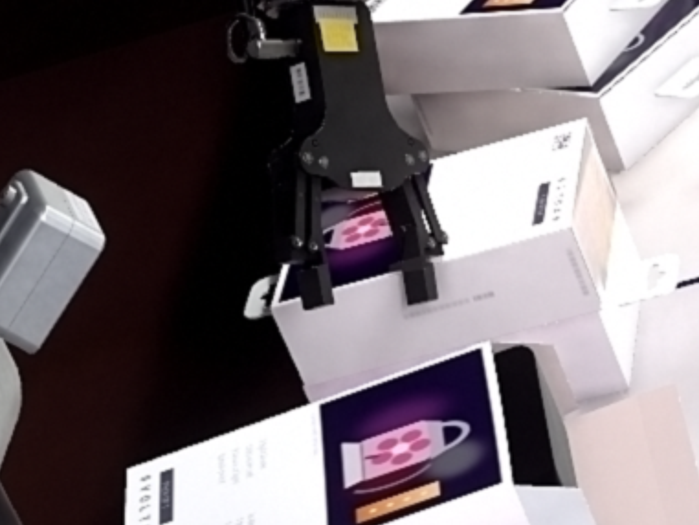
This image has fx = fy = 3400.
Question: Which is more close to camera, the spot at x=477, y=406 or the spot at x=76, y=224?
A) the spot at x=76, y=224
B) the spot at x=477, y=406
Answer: A) the spot at x=76, y=224

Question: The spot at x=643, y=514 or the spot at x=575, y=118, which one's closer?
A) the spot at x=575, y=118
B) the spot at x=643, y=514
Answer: B) the spot at x=643, y=514

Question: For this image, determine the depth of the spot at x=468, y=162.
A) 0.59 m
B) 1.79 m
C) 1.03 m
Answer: B) 1.79 m

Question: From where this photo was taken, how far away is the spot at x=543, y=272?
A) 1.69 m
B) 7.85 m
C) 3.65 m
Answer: A) 1.69 m

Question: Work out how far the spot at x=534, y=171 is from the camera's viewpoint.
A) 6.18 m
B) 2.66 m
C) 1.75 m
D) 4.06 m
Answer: C) 1.75 m

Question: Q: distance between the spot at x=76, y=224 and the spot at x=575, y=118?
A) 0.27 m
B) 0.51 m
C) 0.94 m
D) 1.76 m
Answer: C) 0.94 m

